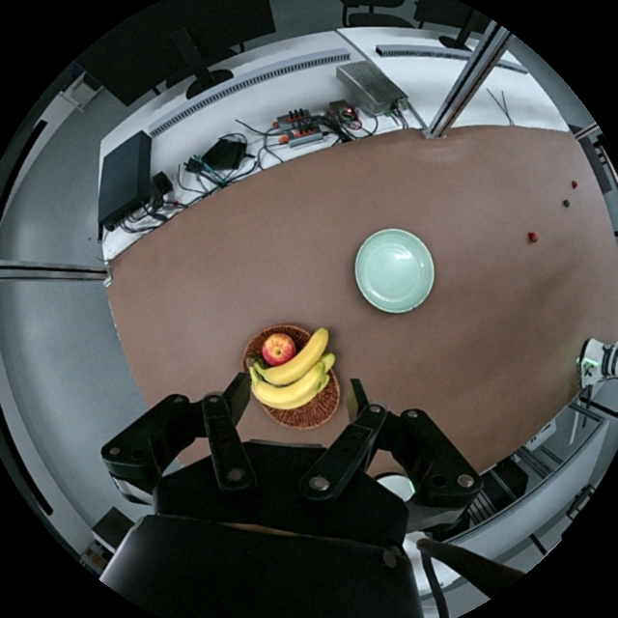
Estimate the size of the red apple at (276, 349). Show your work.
True size ≈ 7.4 cm
Edges: (263, 356), (293, 341)
Size in pixels = √((293 − 263)² + (356 − 341)²) = 34 px
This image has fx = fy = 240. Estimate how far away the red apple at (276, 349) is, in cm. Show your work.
Depth = focal length × true size / size in pixels = 240 × 7.4 / 34 = 52.2 cm
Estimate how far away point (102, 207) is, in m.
0.53
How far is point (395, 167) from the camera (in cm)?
53.2
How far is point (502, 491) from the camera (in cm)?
82.8
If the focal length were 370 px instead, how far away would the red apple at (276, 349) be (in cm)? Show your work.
Depth = focal length × true size / size in pixels = 370 × 7.4 / 34 = 80.5 cm
